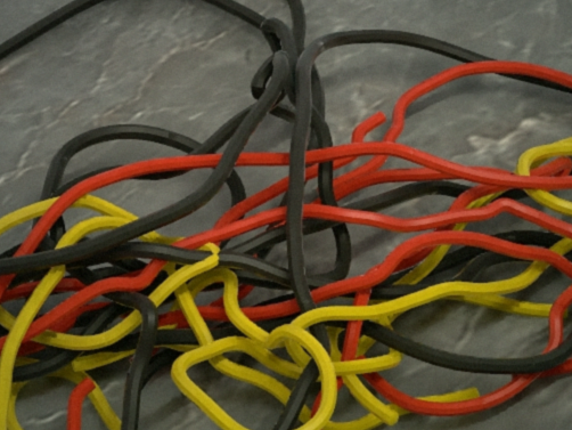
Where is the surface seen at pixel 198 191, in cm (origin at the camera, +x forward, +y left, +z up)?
(52.3, 1.7, 0.5)

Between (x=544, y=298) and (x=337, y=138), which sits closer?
(x=544, y=298)

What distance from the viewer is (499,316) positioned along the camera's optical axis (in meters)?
0.552

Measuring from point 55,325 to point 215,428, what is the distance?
4.0 centimetres

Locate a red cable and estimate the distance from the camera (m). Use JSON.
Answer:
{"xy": [369, 146], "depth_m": 0.541}

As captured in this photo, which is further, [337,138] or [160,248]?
[337,138]

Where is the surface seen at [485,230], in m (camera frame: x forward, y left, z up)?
(0.574, -0.044, -0.003)

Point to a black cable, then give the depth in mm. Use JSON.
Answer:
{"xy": [292, 274], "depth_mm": 522}

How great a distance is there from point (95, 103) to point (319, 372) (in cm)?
13.2

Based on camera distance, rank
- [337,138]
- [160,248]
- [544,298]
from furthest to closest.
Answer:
1. [337,138]
2. [544,298]
3. [160,248]

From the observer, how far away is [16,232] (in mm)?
579

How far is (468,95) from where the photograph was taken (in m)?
0.614

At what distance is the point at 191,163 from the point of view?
1.782ft

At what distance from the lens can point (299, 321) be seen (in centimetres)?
51.5

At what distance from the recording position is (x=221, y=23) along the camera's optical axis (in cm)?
64.1

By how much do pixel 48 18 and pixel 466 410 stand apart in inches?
6.79

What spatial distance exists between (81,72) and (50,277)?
0.117m

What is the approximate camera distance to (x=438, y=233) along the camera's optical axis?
0.527 metres

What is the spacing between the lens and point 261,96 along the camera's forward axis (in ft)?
1.802
